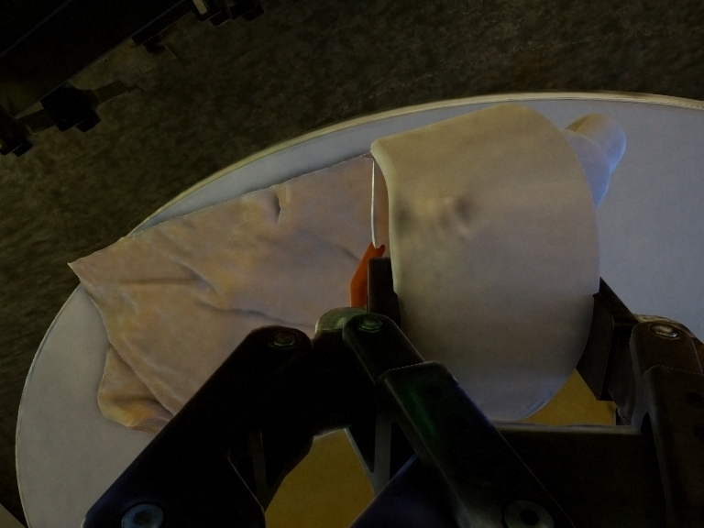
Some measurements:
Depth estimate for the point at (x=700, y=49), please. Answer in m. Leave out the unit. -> 1.093
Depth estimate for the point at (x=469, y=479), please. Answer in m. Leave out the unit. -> 0.078
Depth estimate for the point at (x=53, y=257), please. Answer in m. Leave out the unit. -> 1.509
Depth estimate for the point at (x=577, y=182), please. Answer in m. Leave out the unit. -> 0.145
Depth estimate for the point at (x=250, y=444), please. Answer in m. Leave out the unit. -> 0.099
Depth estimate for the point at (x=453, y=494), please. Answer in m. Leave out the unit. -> 0.078
